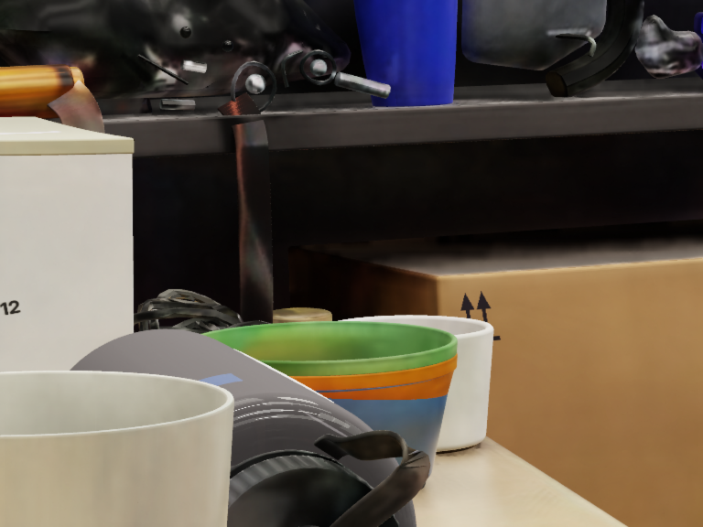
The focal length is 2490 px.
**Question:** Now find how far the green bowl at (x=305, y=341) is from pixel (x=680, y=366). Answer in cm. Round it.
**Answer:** 76 centimetres

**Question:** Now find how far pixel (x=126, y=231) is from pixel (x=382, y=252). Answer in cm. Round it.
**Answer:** 91 centimetres

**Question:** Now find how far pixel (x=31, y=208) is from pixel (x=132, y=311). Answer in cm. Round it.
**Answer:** 6 centimetres

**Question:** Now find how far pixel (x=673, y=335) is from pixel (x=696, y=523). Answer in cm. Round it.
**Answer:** 14 centimetres

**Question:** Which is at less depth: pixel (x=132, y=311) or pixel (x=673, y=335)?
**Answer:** pixel (x=132, y=311)

